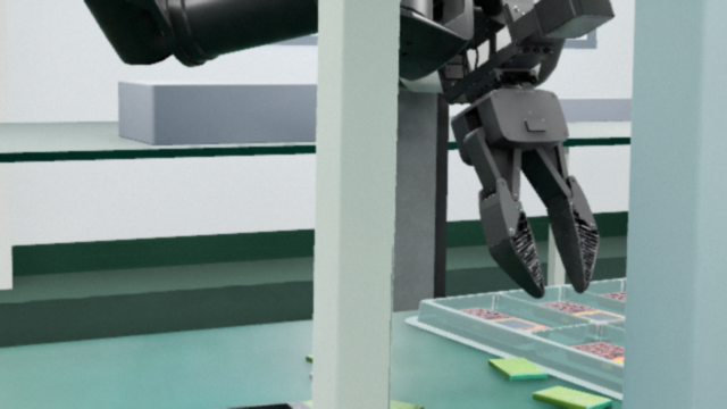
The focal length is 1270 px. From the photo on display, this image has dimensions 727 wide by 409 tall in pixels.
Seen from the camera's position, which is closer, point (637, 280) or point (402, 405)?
point (637, 280)

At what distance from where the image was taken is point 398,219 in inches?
64.07

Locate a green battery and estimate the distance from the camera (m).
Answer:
[521, 369], 1.114 m

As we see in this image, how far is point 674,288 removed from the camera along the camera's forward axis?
1.726 feet

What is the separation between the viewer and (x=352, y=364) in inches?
33.93

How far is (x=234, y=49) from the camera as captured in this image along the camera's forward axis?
1.10m

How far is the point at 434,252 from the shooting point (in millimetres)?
1657

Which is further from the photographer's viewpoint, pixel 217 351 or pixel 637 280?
pixel 217 351

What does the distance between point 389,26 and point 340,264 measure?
16.1cm

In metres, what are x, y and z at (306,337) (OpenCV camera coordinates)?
(-0.056, 0.131, 1.250)

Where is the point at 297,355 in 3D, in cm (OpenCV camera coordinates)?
(-6.2, 14.0, 118.1)

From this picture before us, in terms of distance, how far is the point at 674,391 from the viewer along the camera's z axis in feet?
1.74

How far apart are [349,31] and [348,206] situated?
11.5 cm

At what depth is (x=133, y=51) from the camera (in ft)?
3.81

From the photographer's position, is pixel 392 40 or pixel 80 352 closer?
pixel 392 40

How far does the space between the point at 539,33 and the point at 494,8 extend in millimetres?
61

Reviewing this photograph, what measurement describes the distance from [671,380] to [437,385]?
1.839 ft

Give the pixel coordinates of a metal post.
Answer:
(348, 320)

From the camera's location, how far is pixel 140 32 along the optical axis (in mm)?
1147
